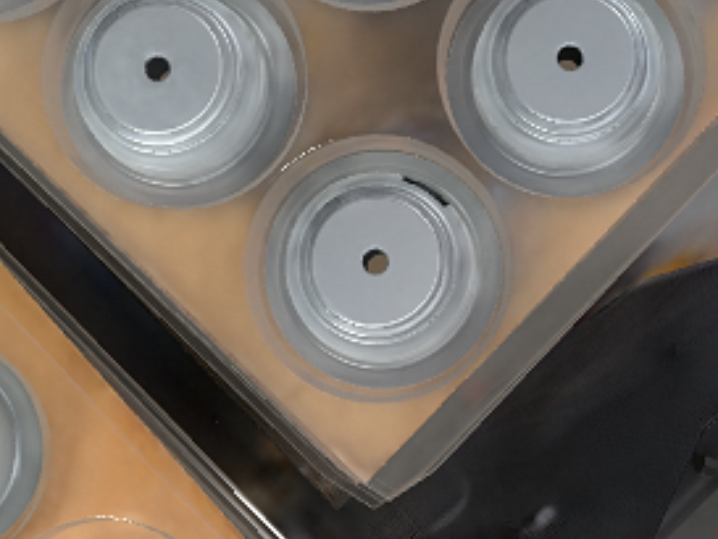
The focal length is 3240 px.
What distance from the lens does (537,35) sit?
1174 mm

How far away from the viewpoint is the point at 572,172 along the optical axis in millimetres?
1237

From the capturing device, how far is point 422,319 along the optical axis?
3.868 feet

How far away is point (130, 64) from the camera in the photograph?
3.871 feet

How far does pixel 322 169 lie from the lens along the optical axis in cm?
125.3

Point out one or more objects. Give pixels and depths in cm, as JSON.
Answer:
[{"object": "grey housing", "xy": [198, 140], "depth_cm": 119.2}]

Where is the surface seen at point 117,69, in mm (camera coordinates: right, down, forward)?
(-88, -73, 1180)

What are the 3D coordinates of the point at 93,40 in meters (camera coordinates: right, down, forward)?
(-0.097, -0.084, 1.188)

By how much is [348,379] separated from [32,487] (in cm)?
16.3

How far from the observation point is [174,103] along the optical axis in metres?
1.178

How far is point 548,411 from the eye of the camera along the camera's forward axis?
1.516 m

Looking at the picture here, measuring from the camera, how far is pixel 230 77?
1.185 metres
